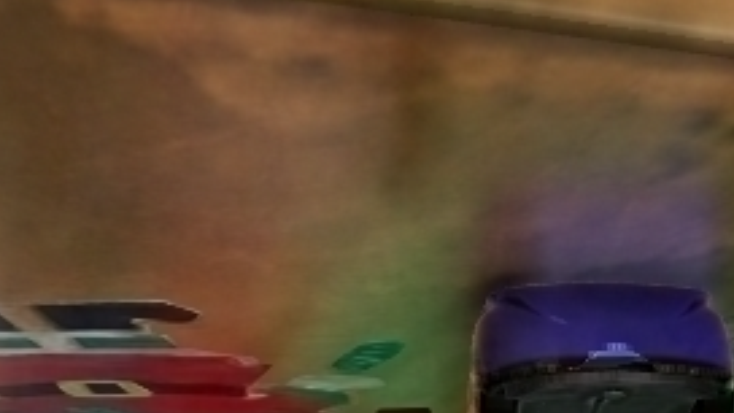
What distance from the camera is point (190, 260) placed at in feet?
0.506

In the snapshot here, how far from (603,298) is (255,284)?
4.3 centimetres

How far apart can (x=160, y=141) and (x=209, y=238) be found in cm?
2.8

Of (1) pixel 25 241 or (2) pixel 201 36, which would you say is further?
(1) pixel 25 241

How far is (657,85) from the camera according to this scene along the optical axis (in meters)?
0.107

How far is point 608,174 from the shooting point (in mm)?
126

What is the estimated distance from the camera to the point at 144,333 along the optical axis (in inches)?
7.37

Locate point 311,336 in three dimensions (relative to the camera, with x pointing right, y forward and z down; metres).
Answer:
(-0.008, 0.188, 0.019)

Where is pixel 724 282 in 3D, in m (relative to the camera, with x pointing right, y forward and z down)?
(0.045, 0.161, 0.009)

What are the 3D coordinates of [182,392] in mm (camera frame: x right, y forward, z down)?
(-32, 227, 32)

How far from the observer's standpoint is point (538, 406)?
15.8 centimetres

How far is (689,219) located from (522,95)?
38 millimetres

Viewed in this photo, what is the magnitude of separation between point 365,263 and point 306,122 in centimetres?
4.2

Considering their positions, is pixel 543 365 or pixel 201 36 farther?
pixel 543 365

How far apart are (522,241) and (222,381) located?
0.087 meters

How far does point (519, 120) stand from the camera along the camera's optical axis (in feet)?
0.373

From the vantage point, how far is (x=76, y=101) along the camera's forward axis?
0.365 feet

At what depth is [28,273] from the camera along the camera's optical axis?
160mm

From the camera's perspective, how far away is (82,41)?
10.1 centimetres

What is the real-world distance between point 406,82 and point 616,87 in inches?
0.69
